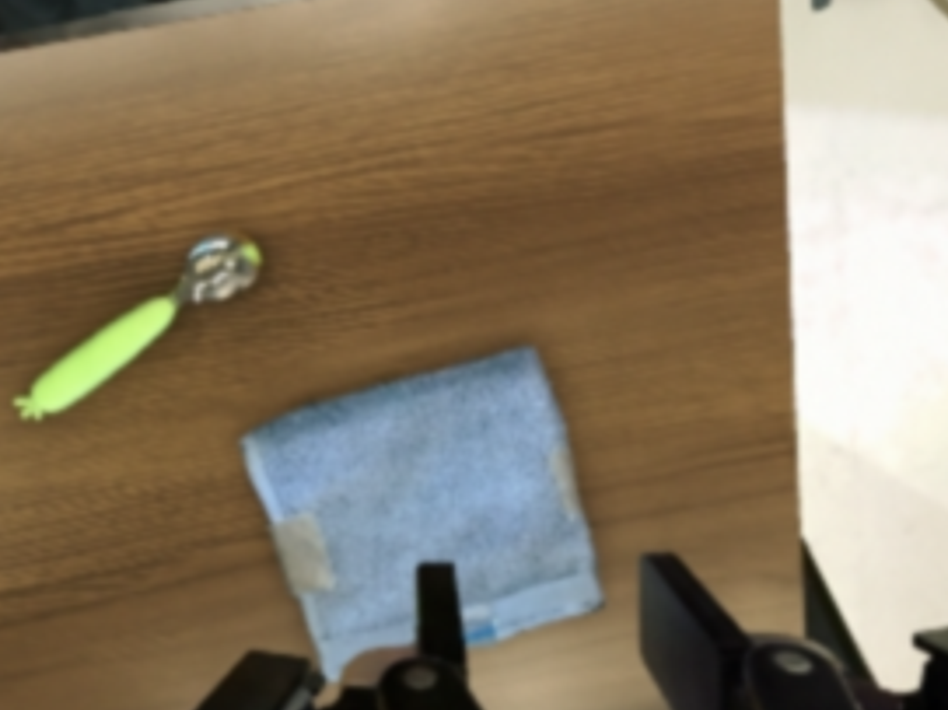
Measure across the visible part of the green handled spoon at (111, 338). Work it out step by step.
Physical span ≈ 14.8 cm
Endpoints: (14, 404), (253, 244)
Span in pixels = √((253 − 14)² + (404 − 244)²) = 288 px
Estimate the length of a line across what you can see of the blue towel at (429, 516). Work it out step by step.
Physical span ≈ 16.8 cm
Endpoints: (280, 557), (573, 477)
Span in pixels = √((573 − 280)² + (557 − 477)²) = 304 px
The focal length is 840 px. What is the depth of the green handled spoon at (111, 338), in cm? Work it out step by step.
Distance = focal length × physical span / span in pixels = 840 × 14.8 / 288 = 43.2 cm
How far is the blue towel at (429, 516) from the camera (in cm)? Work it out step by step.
Distance = focal length × physical span / span in pixels = 840 × 16.8 / 304 = 46.4 cm
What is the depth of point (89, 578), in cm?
47.1
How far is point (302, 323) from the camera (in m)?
0.440
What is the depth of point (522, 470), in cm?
46.0
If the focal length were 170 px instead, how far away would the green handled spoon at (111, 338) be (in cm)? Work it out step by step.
Distance = focal length × physical span / span in pixels = 170 × 14.8 / 288 = 8.7 cm
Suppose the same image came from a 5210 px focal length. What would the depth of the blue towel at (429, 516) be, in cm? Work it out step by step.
Distance = focal length × physical span / span in pixels = 5210 × 16.8 / 304 = 287.9 cm
